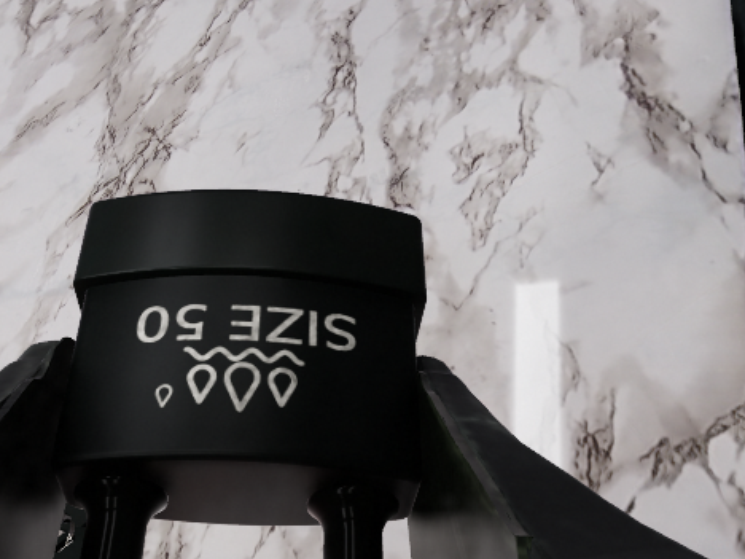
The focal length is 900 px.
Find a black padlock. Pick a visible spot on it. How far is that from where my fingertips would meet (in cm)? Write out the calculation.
Where the fingertips would meet: pixel (249, 330), depth ≈ 14.1 cm
Black padlock: pixel (198, 384), depth ≈ 12.9 cm
Forward = object depth − fingertip depth = 12.9 − 14.1 = -1.2 cm
Right of the fingertips ≈ -0.6 cm
Down from the fingertips ≈ 0.7 cm
Straight-line distance = √(forward² + right² + down²) = √((-1.2)² + (-0.6)² + 0.7²) = 1.5 cm
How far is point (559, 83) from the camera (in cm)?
45.2
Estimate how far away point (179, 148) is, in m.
0.532
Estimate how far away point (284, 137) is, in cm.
50.4
